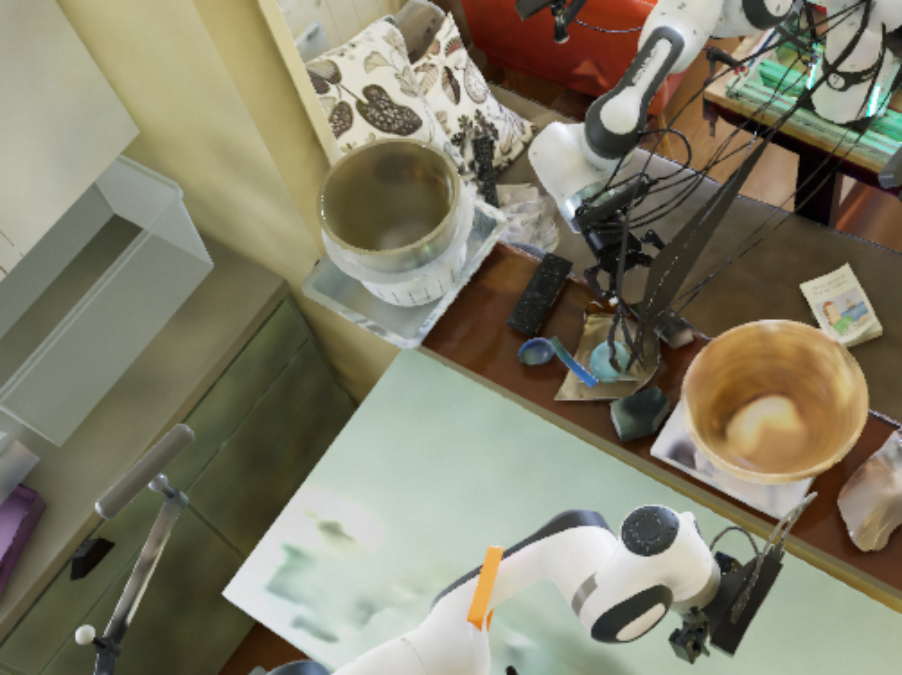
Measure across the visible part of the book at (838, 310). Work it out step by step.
True size ≈ 12.5 cm
Opposite edges: (815, 322), (865, 297)
Size in the image = √((865 - 815)² + (322 - 297)²) = 56 px
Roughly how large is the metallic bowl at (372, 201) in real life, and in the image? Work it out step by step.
True size ≈ 24.0 cm
Opposite edges: (316, 206), (457, 206)
Size in the image = 457 - 316 = 141 px
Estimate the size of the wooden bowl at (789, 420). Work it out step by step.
True size ≈ 28.2 cm
Opposite edges: (680, 402), (867, 402)
Size in the image = 867 - 680 = 187 px
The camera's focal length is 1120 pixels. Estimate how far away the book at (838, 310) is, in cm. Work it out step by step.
Distance = focal length · true size / size in the image = 1120 · 12.5 / 56 = 250.0 cm
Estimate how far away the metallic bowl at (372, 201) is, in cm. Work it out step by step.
Distance = focal length · true size / size in the image = 1120 · 24.0 / 141 = 190.6 cm
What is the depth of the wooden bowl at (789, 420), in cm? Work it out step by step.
Distance = focal length · true size / size in the image = 1120 · 28.2 / 187 = 168.9 cm
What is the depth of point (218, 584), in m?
2.616
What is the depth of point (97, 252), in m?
2.384
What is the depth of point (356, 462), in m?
2.084
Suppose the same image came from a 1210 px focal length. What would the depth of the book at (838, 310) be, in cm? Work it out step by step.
Distance = focal length · true size / size in the image = 1210 · 12.5 / 56 = 270.1 cm
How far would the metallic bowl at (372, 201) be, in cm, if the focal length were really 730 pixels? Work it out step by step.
Distance = focal length · true size / size in the image = 730 · 24.0 / 141 = 124.3 cm
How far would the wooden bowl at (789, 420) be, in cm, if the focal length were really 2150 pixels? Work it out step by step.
Distance = focal length · true size / size in the image = 2150 · 28.2 / 187 = 324.2 cm
